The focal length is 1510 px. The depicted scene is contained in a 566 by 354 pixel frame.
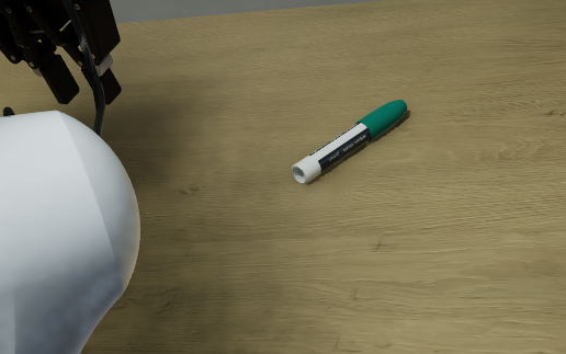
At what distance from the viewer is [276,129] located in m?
1.320

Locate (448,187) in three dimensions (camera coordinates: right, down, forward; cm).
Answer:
(12.8, 0.9, 117.2)

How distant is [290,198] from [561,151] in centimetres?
21.7

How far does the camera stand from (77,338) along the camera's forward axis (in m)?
0.696

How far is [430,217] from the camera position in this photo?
1140 mm

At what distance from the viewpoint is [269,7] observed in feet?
6.420

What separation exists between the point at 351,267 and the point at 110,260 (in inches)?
17.54

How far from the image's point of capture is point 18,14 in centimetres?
117.1

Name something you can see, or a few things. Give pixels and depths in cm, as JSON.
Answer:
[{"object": "whiteboard marker", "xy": [342, 149], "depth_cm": 123.8}]

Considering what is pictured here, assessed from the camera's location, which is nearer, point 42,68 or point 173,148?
point 42,68

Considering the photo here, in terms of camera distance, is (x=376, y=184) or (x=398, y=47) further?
(x=398, y=47)

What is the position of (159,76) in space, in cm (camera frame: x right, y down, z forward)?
(-12.1, -9.9, 147.2)

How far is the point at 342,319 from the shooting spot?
104.9cm

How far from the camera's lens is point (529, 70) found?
131.5cm

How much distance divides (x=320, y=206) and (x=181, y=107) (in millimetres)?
259

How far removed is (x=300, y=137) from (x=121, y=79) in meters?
0.263

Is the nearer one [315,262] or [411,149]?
[315,262]

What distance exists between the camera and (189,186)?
1.263 m
